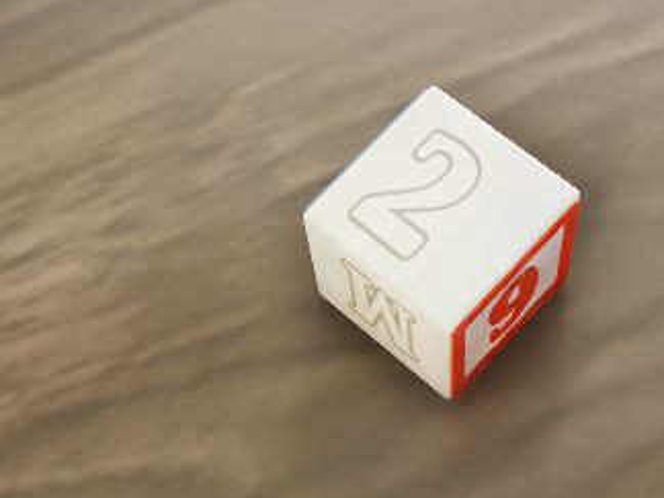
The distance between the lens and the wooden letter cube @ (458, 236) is 0.206 metres.
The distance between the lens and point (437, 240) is 0.206 metres.
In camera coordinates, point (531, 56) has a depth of 0.252 metres.
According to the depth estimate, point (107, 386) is 0.232 metres from the camera.
